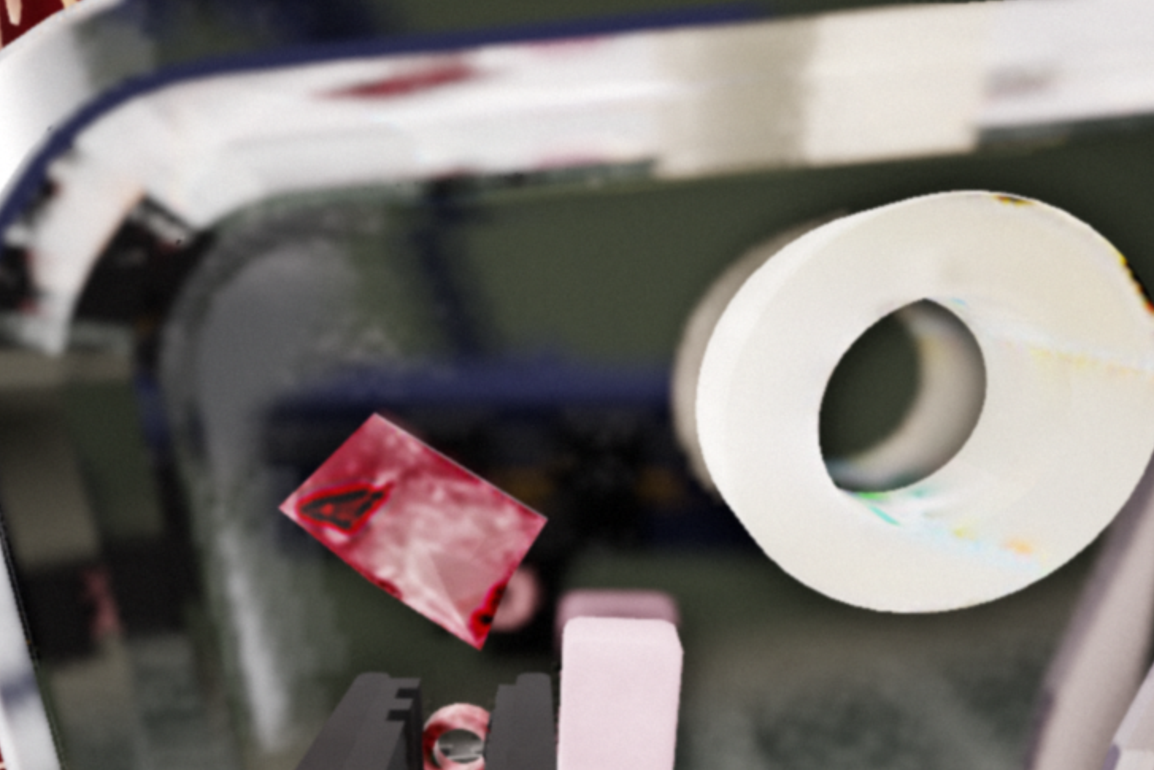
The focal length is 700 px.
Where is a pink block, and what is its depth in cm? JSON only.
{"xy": [635, 723], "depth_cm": 9.5}
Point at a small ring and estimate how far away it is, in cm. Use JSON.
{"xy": [464, 715], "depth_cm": 7.8}
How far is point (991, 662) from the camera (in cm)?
10.1
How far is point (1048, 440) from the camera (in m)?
0.080
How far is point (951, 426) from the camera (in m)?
0.094
